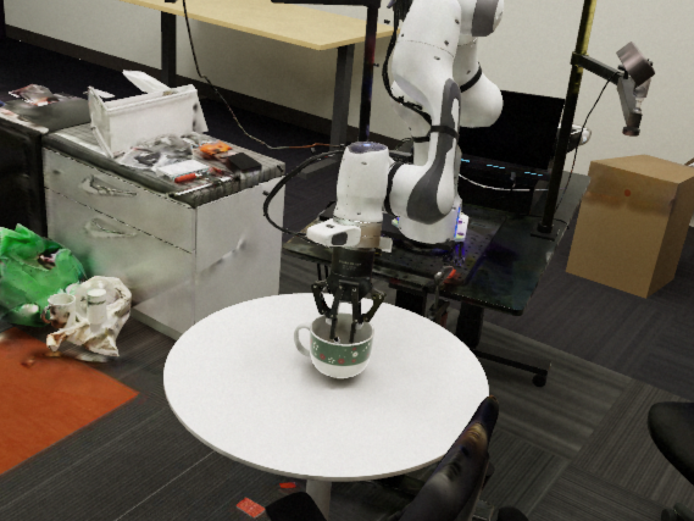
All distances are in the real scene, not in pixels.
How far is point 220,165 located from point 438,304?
4.156 ft

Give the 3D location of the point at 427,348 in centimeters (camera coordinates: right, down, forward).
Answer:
(16.1, 17.6, 170.4)

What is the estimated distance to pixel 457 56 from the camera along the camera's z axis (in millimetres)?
1787

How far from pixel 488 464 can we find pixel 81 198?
2325 mm

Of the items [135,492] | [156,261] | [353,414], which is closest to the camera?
[353,414]

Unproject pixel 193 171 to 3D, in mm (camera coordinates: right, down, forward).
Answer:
(-507, -293, 2816)

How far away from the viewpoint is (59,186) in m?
3.10

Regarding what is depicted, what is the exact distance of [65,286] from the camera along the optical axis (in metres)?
3.02

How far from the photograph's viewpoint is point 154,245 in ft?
9.45

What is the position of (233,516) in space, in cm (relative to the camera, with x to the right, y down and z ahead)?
(-30.1, 67.9, 225.6)

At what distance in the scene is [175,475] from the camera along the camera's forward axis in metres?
2.38

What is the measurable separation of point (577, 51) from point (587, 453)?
1267mm

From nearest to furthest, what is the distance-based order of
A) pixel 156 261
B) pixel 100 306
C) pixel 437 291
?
pixel 437 291
pixel 100 306
pixel 156 261

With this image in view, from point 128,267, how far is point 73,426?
2.178 feet

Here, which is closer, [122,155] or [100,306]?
[100,306]

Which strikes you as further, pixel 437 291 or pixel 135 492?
pixel 135 492

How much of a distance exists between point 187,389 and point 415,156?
2.657 ft

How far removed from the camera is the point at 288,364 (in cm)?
161.3

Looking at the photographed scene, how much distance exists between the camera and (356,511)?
231.2cm

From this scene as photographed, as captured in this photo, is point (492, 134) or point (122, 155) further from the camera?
point (122, 155)

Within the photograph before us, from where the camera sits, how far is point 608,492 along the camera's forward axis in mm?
2474

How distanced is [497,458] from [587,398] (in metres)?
0.51

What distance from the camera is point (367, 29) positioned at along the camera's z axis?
86.17 inches
